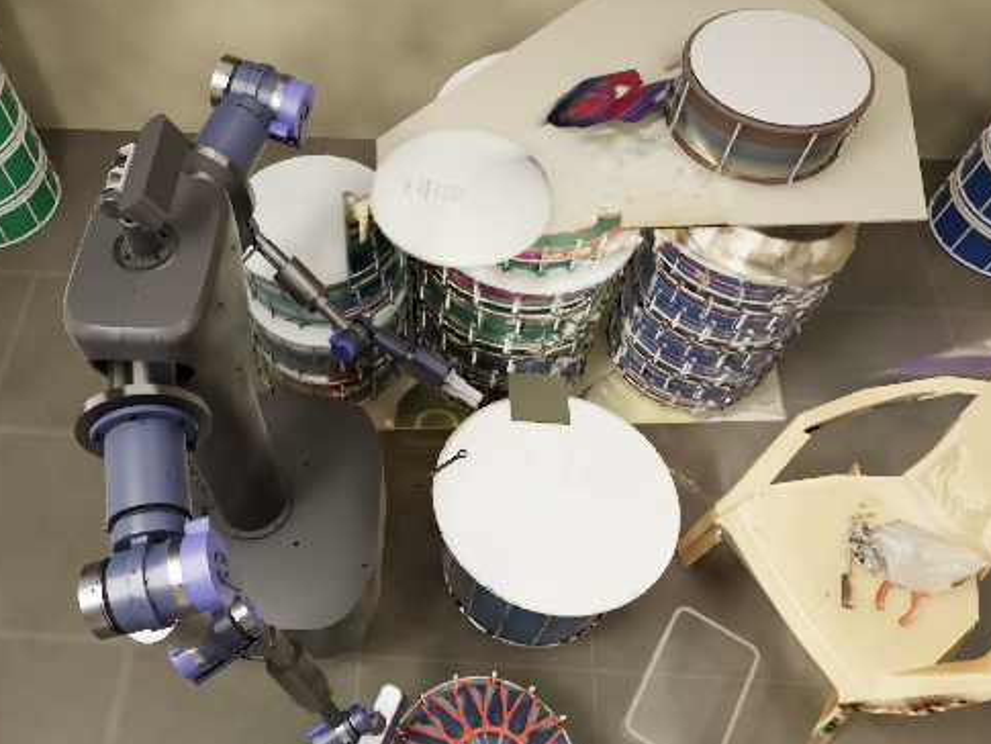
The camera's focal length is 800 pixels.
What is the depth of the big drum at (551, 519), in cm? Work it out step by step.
True size ≈ 53.5 cm
Opposite edges: (443, 536), (677, 500)
Apparent size = √((677 - 443)² + (536 - 500)²) = 237 px
Depth = focal length × true size / apparent size = 800 × 53.5 / 237 = 180.6 cm
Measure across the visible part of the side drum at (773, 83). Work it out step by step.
True size ≈ 40.4 cm
Opposite edges: (740, 181), (798, 14)
Apparent size = √((798 - 740)² + (181 - 14)²) = 177 px
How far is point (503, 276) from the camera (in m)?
1.90
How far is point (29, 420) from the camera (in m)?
2.44
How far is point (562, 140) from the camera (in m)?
1.81
